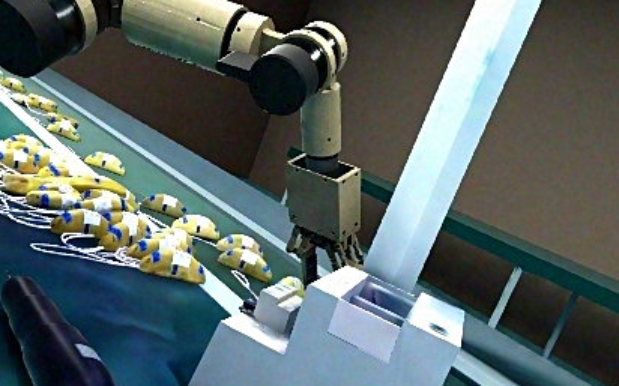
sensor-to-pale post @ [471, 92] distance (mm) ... 581
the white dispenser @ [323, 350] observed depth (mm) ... 469
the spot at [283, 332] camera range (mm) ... 513
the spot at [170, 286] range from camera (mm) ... 745
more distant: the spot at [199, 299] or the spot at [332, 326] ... spot at [199, 299]
